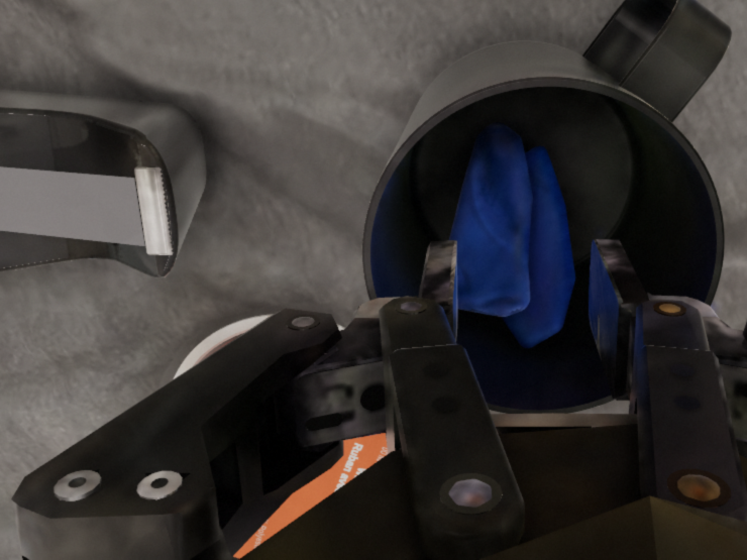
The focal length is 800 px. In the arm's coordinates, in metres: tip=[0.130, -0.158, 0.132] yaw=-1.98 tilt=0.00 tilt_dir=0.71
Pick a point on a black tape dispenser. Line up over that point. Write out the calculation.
Black tape dispenser: at (97, 166)
Where the gripper would land: (515, 230)
Error right in the image ≈ -0.122 m
Error up in the image ≈ 0.015 m
Image right, in the arm's axes = (cos(yaw), sin(yaw)) = (cos(-1.98), sin(-1.98)) = (-0.398, -0.917)
Image up, in the arm's axes = (-sin(yaw), cos(yaw)) = (0.917, -0.398)
Move = error right × image right + error up × image up = -0.122 × (-0.398, -0.917) + 0.015 × (0.917, -0.398) = (0.062, 0.106) m
Target = tip + move = (0.130, -0.158) + (0.062, 0.106) = (0.192, -0.052) m
Length of the move = √(0.062² + 0.106²) = 0.123 m
Lined up to begin with (within 0.02 m)? 0.123 ≥ 0.02, so no
